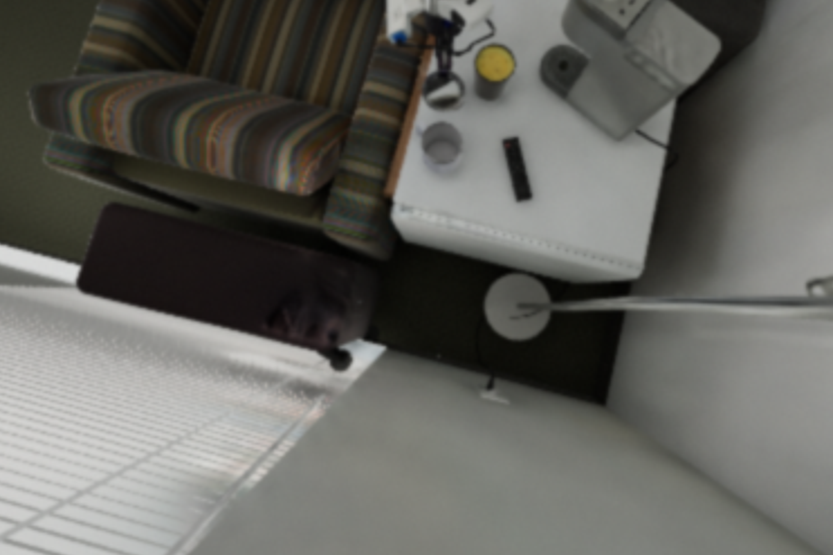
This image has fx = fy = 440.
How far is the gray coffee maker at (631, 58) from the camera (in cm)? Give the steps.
Real span ≈ 26.6 cm
Endpoints: (566, 5), (677, 96)
Span in the image = sqrt((677 - 566)^2 + (96 - 5)^2) = 144 px
Distance from the camera = focal length * real span / span in the image = 440 * 26.6 / 144 = 81.3 cm
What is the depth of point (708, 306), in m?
0.53
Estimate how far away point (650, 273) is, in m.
1.49
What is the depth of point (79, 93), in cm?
96.0
